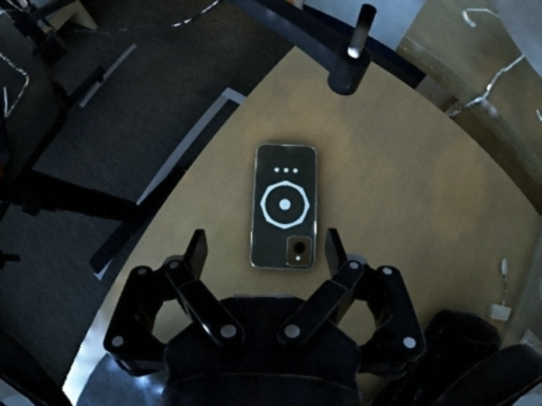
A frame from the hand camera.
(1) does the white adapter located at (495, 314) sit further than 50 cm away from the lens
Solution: no
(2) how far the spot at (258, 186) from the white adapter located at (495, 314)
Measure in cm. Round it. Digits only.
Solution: 42
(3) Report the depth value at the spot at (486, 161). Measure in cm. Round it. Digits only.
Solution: 31
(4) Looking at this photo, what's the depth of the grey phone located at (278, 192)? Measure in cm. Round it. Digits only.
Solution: 29
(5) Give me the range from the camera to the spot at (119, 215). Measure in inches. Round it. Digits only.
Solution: 33
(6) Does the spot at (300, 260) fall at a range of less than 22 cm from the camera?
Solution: no
